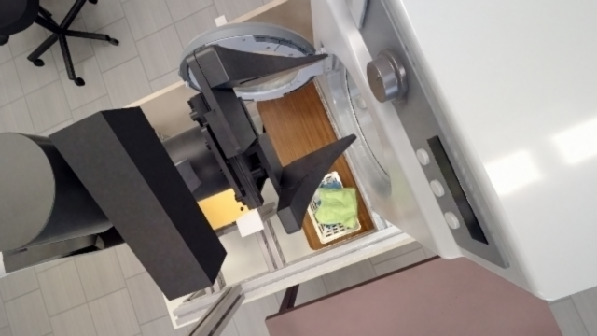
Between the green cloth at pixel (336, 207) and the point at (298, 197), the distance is 411 mm.
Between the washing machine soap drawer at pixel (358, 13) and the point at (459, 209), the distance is 199 mm.
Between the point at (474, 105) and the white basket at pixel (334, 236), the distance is 464 mm.
